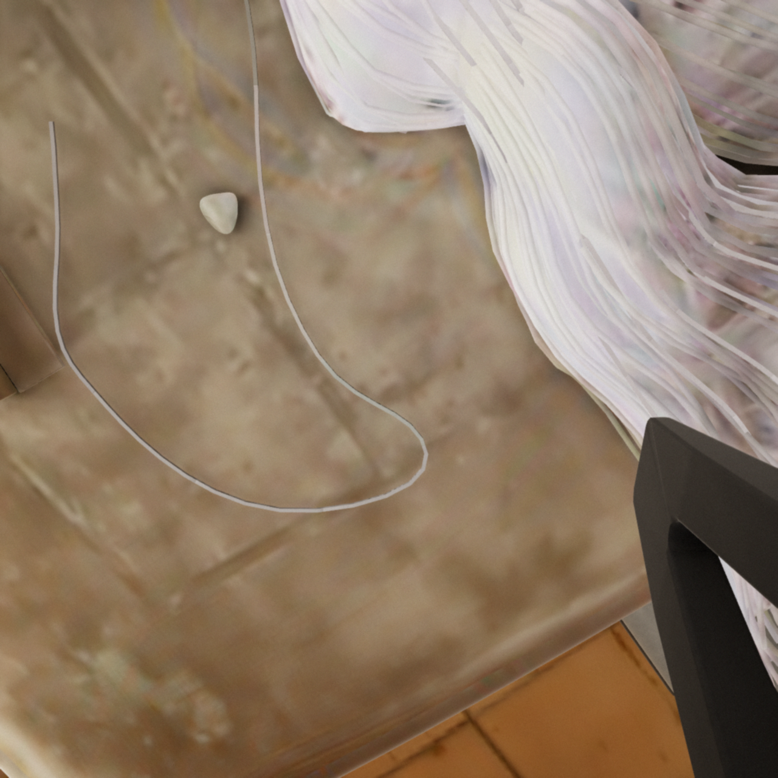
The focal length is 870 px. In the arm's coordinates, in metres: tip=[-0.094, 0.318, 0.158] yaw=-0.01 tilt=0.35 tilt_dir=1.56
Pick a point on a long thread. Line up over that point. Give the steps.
Long thread: at (138, 437)
Going straight down, the gripper lands at: (347, 333)
Error right in the image ~ -0.056 m
Error up in the image ~ -0.028 m
Image right, in the arm's axes = (cos(yaw), sin(yaw)) = (cos(-0.01), sin(-0.01)) = (1.000, -0.010)
Image up, in the arm's axes = (-sin(yaw), cos(yaw)) = (0.010, 1.000)
Move = error right * image right + error up * image up = -0.056 * (1.000, -0.010) + (-0.028) * (0.010, 1.000) = (-0.056, -0.027) m
Goal = tip + move = (-0.094, 0.318) + (-0.056, -0.027) = (-0.150, 0.291) m
Length of the move = sqrt((-0.056)**2 + (-0.027)**2) = 0.062 m
Already lined up (within 0.02 m)? 0.062 >= 0.02, so no
